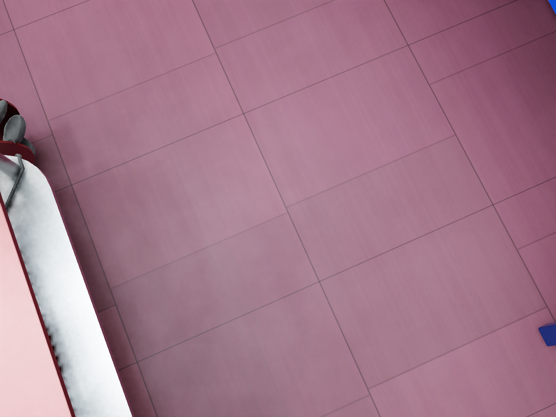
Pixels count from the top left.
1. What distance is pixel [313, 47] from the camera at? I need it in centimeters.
97.6 cm
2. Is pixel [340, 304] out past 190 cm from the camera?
Nope
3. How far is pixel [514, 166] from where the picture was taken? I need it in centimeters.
92.6 cm
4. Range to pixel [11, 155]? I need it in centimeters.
83.1 cm
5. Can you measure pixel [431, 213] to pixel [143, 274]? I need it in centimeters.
46.1 cm
